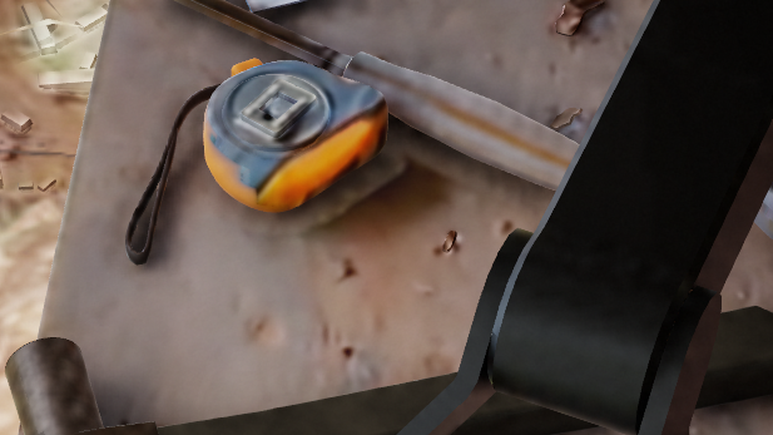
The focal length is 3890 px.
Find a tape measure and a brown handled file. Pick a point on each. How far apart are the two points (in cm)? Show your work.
Tape measure: pixel (266, 152), depth ≈ 148.6 cm
Brown handled file: pixel (508, 151), depth ≈ 150.8 cm
Offset in the image plane ≈ 9.4 cm
Depth offset = 150.8 - 148.6 = 2.2 cm
Total distance = √(offset in the image plane² + depth offset²) = √(9.4² + 2.2²) = 9.7 cm
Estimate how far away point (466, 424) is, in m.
1.415
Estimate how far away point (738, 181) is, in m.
0.895
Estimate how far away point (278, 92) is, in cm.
150.1
